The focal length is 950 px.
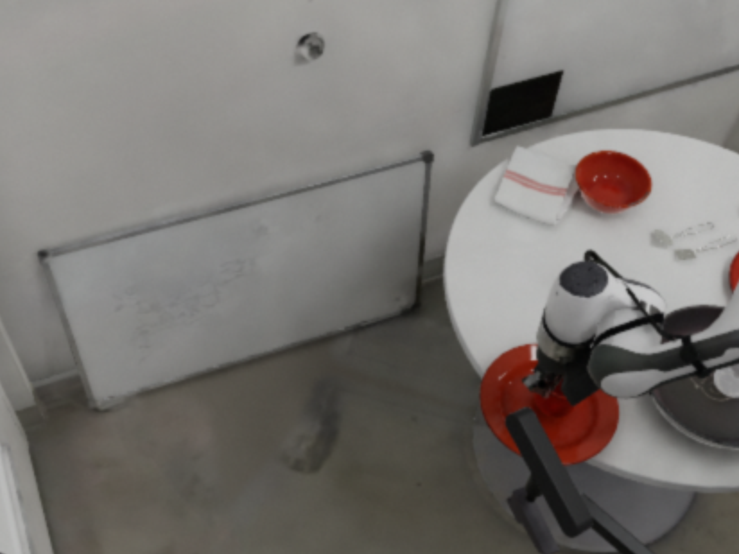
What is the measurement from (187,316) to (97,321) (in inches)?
9.13

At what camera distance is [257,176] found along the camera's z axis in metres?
2.24

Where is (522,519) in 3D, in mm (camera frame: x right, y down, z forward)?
(212, 335, 1310)

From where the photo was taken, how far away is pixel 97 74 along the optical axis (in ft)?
6.01

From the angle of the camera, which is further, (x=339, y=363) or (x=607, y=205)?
(x=339, y=363)

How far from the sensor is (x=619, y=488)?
247.3 centimetres

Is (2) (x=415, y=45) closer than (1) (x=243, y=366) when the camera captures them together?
Yes

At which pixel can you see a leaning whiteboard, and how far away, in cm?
[126,300], 232.8 cm

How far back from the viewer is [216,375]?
264.3cm

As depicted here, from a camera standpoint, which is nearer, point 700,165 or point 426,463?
point 700,165

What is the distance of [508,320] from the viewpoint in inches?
75.20

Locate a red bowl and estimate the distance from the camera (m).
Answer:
(603,178), 2.151 m

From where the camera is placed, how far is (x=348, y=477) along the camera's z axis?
2.48 meters

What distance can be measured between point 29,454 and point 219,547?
577mm

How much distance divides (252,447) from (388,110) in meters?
0.96

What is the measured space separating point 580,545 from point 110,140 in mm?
1496

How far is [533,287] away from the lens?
196.3cm

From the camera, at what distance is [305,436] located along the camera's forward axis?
254.3cm

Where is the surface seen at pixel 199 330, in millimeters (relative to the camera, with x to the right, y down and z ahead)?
(-452, 144, 2509)

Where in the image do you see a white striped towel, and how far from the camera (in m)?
[542, 190], 2.106 m
